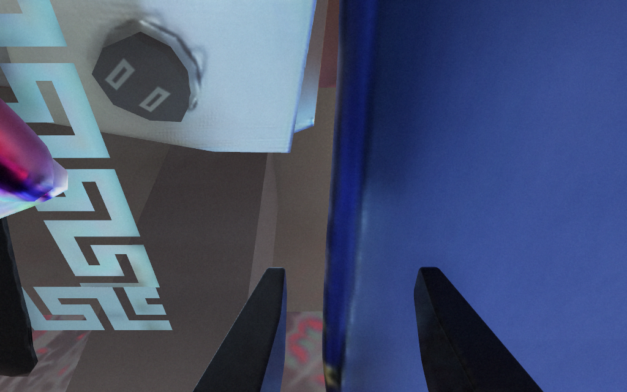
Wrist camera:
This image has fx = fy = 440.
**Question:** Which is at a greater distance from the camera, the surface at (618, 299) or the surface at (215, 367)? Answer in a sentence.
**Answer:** Of the surface at (618, 299) and the surface at (215, 367), the more distant from the viewpoint is the surface at (618, 299).

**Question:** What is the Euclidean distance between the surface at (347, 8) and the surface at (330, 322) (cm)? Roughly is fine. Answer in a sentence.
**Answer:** The segment joining the surface at (347, 8) and the surface at (330, 322) has a length of 10 centimetres.

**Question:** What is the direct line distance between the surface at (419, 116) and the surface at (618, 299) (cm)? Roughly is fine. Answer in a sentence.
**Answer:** distance from the surface at (419, 116) to the surface at (618, 299) is roughly 9 centimetres

